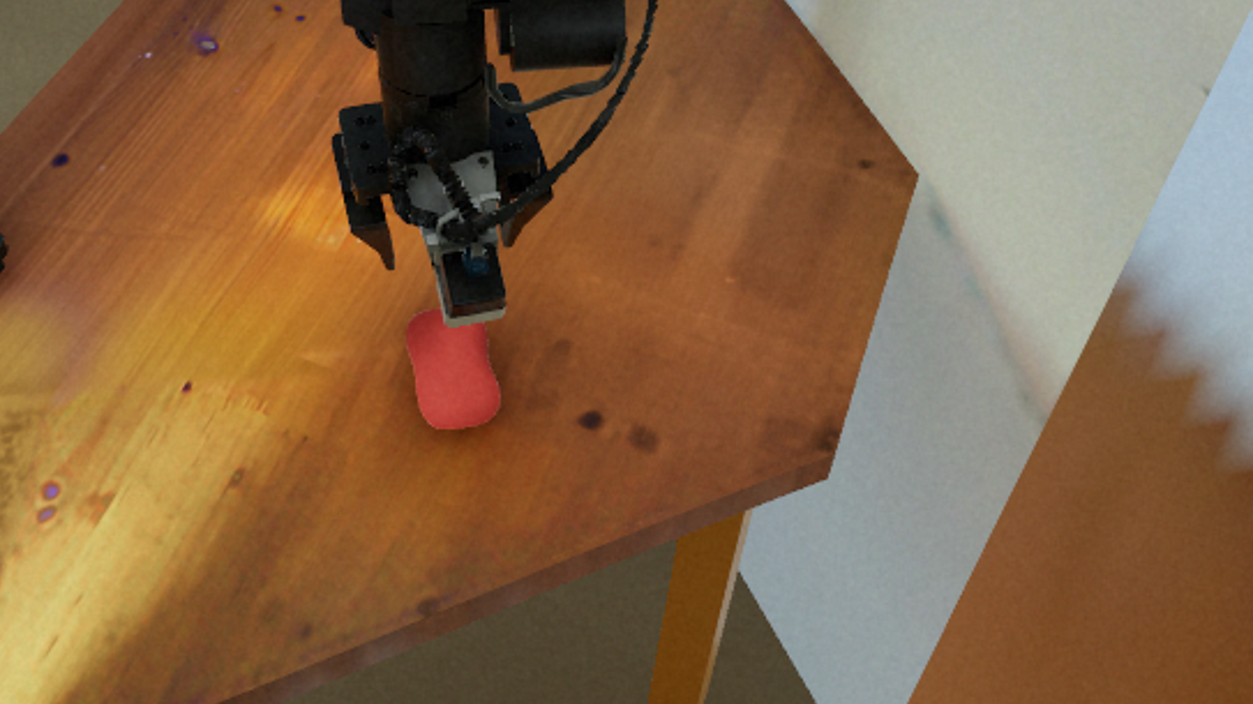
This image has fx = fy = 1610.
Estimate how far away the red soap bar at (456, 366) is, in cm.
96.6
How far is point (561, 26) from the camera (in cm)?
81.1
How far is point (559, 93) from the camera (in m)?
0.841
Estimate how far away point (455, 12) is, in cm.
77.2
